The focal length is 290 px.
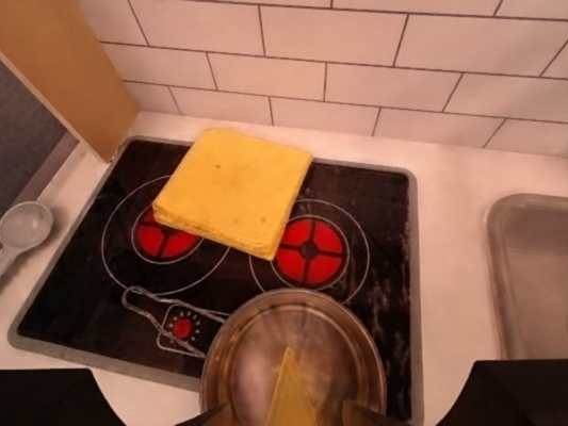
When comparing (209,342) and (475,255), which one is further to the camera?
(475,255)

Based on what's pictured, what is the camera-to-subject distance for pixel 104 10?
0.221 meters

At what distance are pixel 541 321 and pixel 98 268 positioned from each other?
0.372 metres

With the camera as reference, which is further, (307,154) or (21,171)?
(21,171)

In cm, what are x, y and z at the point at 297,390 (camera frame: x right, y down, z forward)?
(0.7, 8.8, 14.2)

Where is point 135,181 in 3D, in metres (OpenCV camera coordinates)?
(-0.132, -0.028, 0.259)

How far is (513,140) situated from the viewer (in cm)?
24.8

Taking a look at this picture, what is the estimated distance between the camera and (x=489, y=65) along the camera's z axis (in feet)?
0.651

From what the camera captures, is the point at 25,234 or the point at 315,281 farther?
the point at 25,234

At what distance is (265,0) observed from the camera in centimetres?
19.2

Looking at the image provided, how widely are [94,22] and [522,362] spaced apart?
31.8 cm

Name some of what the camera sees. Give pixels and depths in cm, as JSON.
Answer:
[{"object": "cheese", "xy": [293, 393], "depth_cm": 14.1}, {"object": "yellow folded cloth", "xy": [216, 194], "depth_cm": 23.9}, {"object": "spoon", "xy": [34, 217], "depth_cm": 24.2}]

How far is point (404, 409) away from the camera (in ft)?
0.551

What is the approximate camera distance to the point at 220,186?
0.243 meters

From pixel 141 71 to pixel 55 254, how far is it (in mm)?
172

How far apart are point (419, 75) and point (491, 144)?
0.104m

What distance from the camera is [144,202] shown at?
24.8 cm

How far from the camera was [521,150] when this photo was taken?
0.256 meters
